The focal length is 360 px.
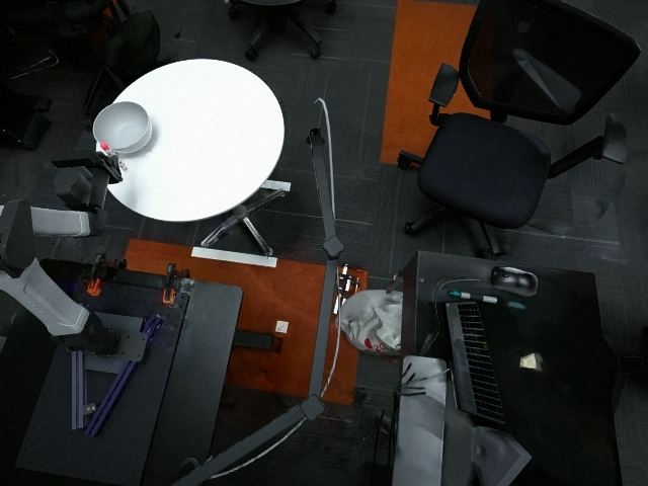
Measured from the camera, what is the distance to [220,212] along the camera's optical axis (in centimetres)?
106.4

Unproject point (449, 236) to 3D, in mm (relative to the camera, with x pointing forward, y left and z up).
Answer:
(1796, -630, 33)

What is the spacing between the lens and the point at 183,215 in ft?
3.491

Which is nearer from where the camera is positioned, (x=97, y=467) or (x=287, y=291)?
(x=97, y=467)

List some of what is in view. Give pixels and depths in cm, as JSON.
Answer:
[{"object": "screw clamps", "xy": [346, 266], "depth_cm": 173.8}, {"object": "dark keyboard", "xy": [468, 346], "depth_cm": 88.6}, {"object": "computer mouse", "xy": [522, 281], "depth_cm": 92.3}, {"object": "office chair", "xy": [483, 167], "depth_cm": 139.7}, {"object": "desk chair", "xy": [132, 41], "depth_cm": 180.9}, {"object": "gray bowl", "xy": [110, 125], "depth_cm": 114.0}]

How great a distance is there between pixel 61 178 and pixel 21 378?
0.532m

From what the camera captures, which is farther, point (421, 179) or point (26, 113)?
point (26, 113)

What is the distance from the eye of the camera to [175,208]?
107.2 cm

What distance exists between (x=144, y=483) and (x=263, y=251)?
1.091 m

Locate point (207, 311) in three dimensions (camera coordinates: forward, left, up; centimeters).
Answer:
(96.3, 31.6, -18.5)

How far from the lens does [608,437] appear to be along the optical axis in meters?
0.847

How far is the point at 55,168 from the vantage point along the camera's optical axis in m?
1.961

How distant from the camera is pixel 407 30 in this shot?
221.7 cm

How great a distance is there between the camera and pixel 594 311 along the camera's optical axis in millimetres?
937

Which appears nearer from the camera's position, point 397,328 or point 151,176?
point 151,176

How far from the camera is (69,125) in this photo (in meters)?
2.048

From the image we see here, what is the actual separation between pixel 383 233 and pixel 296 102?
929 mm

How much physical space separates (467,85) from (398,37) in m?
1.073
